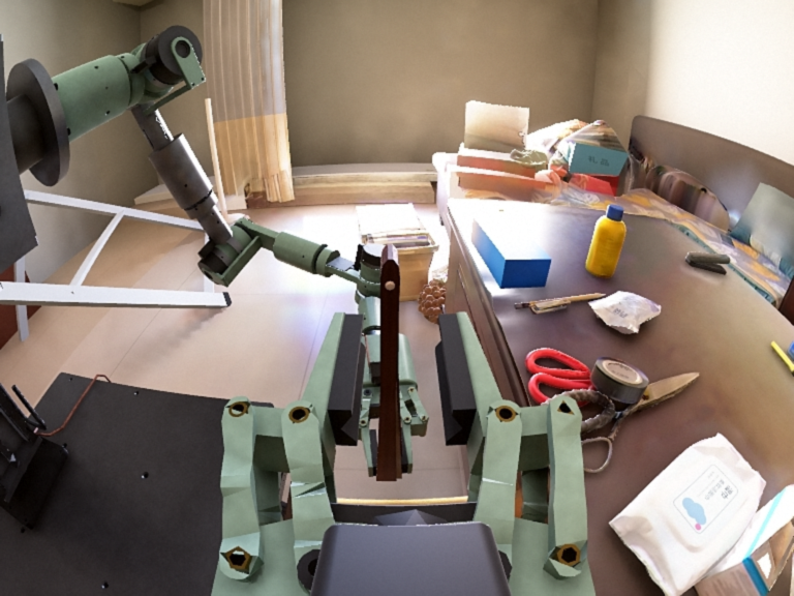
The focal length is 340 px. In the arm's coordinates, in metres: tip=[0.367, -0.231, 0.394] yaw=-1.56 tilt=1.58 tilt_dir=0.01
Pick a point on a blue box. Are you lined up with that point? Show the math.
Blue box: pixel (507, 267)
Where the gripper would land, going straight down: (398, 566)
Offset right in the image ≈ 0.160 m
Offset up in the image ≈ 0.313 m
Image right, in the arm's axes = (cos(yaw), sin(yaw)) = (cos(-1.56), sin(-1.56)) = (0.011, -1.000)
Image up, in the arm's axes = (-sin(yaw), cos(yaw)) = (1.000, 0.011)
Move = offset right × image right + offset up × image up = 0.160 × (0.011, -1.000) + 0.313 × (1.000, 0.011) = (0.315, -0.157) m
New position = tip + move = (0.367, -0.231) + (0.315, -0.157) = (0.682, -0.388) m
Distance to move = √(0.315² + (-0.157)²) = 0.352 m
Lined up (within 0.02 m)? 0.352 ≥ 0.02, so no
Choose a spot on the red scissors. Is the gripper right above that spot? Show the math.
Red scissors: pixel (552, 375)
Where the gripper would land, going straight down: (398, 566)
Offset right in the image ≈ 0.167 m
Offset up in the image ≈ 0.123 m
Image right, in the arm's axes = (cos(yaw), sin(yaw)) = (cos(-1.56), sin(-1.56)) = (0.011, -1.000)
Image up, in the arm's axes = (-sin(yaw), cos(yaw)) = (1.000, 0.011)
Move = offset right × image right + offset up × image up = 0.167 × (0.011, -1.000) + 0.123 × (1.000, 0.011) = (0.125, -0.166) m
New position = tip + move = (0.367, -0.231) + (0.125, -0.166) = (0.492, -0.397) m
Distance to move = √(0.125² + (-0.166)²) = 0.208 m
Lined up (within 0.02 m)? 0.208 ≥ 0.02, so no
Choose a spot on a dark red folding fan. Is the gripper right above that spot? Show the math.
Dark red folding fan: pixel (387, 429)
Where the gripper would land, going straight down: (398, 566)
Offset right in the image ≈ -0.009 m
Offset up in the image ≈ 0.056 m
Image right, in the arm's axes = (cos(yaw), sin(yaw)) = (cos(-1.56), sin(-1.56)) = (0.011, -1.000)
Image up, in the arm's axes = (-sin(yaw), cos(yaw)) = (1.000, 0.011)
Move = offset right × image right + offset up × image up = -0.009 × (0.011, -1.000) + 0.056 × (1.000, 0.011) = (0.056, 0.010) m
New position = tip + move = (0.367, -0.231) + (0.056, 0.010) = (0.423, -0.221) m
Distance to move = √(0.056² + 0.010²) = 0.057 m
Lined up (within 0.02 m)? 0.057 ≥ 0.02, so no
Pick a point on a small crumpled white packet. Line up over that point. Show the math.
Small crumpled white packet: pixel (627, 314)
Where the gripper would land, going straight down: (398, 566)
Offset right in the image ≈ 0.314 m
Offset up in the image ≈ 0.206 m
Image right, in the arm's axes = (cos(yaw), sin(yaw)) = (cos(-1.56), sin(-1.56)) = (0.011, -1.000)
Image up, in the arm's axes = (-sin(yaw), cos(yaw)) = (1.000, 0.011)
Move = offset right × image right + offset up × image up = 0.314 × (0.011, -1.000) + 0.206 × (1.000, 0.011) = (0.209, -0.312) m
New position = tip + move = (0.367, -0.231) + (0.209, -0.312) = (0.576, -0.543) m
Distance to move = √(0.209² + (-0.312)²) = 0.376 m
Lined up to begin with (within 0.02 m)? 0.376 ≥ 0.02, so no
